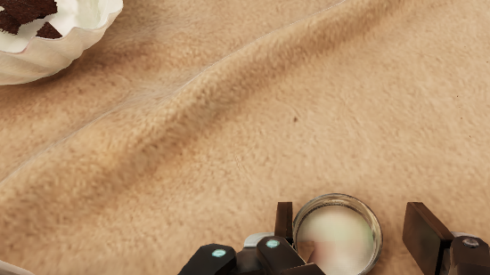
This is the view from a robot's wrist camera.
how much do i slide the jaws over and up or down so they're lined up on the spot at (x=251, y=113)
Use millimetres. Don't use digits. fifty-one millimetres to the left, forty-two millimetres up
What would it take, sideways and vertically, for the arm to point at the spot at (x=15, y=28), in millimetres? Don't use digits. two hundred thirteen millimetres to the left, ninety-three millimetres up
